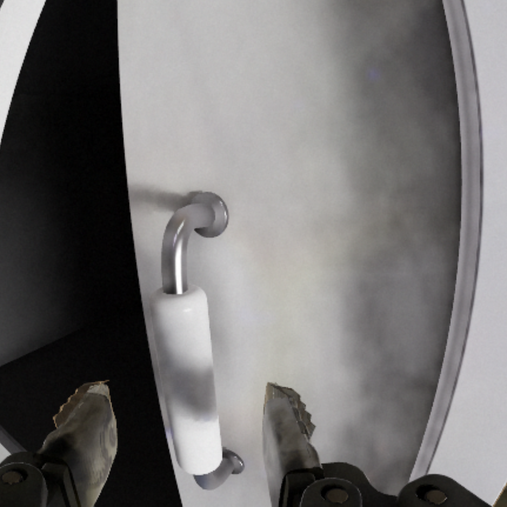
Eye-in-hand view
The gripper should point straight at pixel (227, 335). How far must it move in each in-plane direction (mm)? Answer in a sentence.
Move the gripper 13 mm to the right and 21 mm up.
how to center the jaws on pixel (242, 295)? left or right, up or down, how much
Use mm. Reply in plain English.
Needs 18 mm to the right and 39 mm up to point at pixel (242, 295).
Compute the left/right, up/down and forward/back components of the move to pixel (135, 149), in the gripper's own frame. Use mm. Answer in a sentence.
In the end effector's own frame, reaching pixel (135, 149) takes a move of 23 mm to the left, 92 mm up and 29 mm forward.
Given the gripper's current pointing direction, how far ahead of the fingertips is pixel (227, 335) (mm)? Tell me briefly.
About 20 mm.
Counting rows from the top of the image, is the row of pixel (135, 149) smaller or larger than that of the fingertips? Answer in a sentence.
The row number is smaller for pixel (135, 149).
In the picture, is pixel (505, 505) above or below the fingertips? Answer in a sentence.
Pixel (505, 505) appears below the fingertips in the picture.
